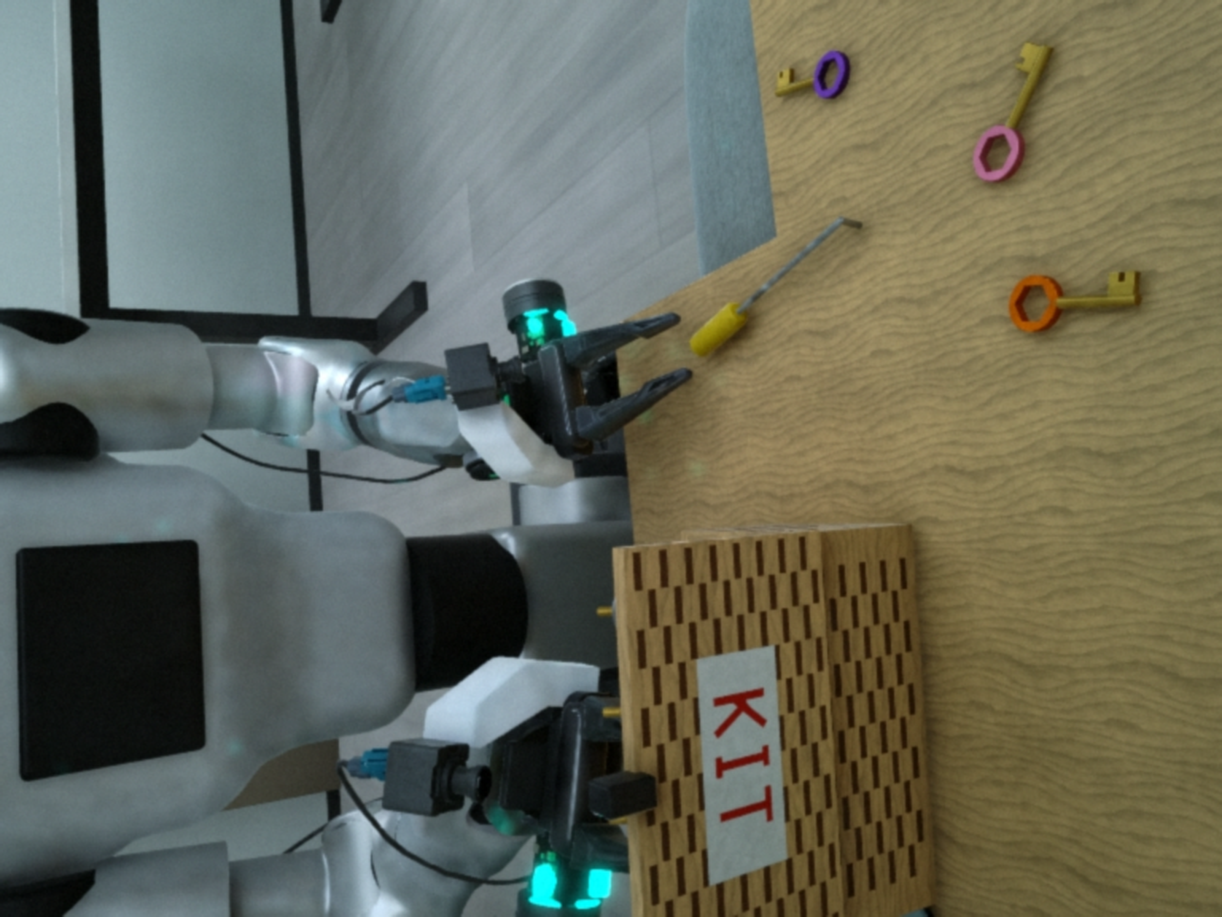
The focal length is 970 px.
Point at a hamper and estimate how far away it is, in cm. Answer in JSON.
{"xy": [735, 686], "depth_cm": 37.3}
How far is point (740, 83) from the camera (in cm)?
59.2
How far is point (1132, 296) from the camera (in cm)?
34.2
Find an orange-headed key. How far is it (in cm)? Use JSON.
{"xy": [1128, 290], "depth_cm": 34.3}
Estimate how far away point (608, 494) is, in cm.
89.7
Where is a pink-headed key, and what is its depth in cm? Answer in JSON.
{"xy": [1011, 166], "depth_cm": 38.4}
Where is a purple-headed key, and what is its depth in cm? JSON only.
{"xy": [844, 64], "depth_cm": 46.6}
